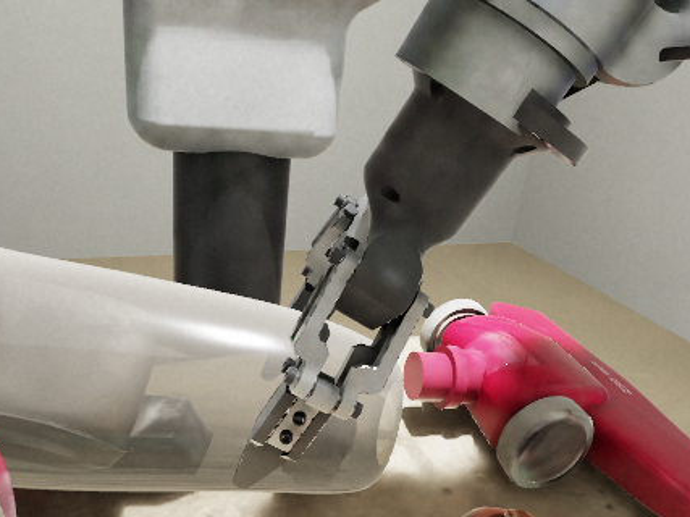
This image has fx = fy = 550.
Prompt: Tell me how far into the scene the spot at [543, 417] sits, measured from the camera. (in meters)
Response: 0.282 m

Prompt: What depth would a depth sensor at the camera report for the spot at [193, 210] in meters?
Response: 0.600 m

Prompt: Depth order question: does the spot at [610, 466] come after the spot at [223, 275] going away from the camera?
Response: no

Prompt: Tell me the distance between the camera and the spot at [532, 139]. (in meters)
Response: 0.196 m

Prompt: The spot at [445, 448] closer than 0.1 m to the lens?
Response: no

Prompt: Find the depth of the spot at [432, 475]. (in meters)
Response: 0.302 m

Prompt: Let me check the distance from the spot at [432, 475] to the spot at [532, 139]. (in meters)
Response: 0.194 m

